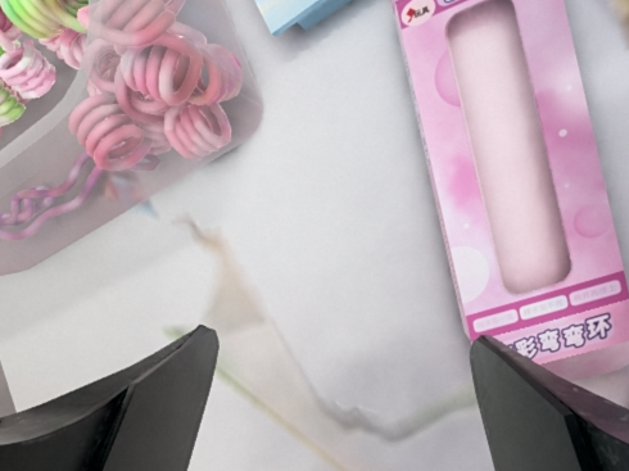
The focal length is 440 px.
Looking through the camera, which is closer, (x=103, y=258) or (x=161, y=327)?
(x=161, y=327)

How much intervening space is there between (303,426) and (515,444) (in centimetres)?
20.9

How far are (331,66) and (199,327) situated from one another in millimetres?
197

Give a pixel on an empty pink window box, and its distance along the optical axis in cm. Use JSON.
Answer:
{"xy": [523, 60], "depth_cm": 21.2}

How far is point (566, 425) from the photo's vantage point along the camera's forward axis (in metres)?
0.08

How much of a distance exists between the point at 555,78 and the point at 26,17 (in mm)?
294

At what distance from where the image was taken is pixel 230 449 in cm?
32.0

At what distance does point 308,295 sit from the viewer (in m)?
0.29

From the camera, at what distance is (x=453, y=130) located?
0.744 ft

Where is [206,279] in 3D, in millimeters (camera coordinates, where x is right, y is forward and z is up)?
(-78, 323, -32)

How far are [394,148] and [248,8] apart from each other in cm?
14.3

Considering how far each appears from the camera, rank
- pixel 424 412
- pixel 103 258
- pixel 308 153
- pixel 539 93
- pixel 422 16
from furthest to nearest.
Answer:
pixel 103 258, pixel 308 153, pixel 424 412, pixel 422 16, pixel 539 93

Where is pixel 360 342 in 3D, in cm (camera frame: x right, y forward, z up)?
(2.9, 27.6, -6.7)

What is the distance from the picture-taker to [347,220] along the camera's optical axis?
276 mm

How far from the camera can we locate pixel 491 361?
0.12 meters

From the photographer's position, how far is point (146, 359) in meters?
0.11

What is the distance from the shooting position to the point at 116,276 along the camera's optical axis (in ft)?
1.18
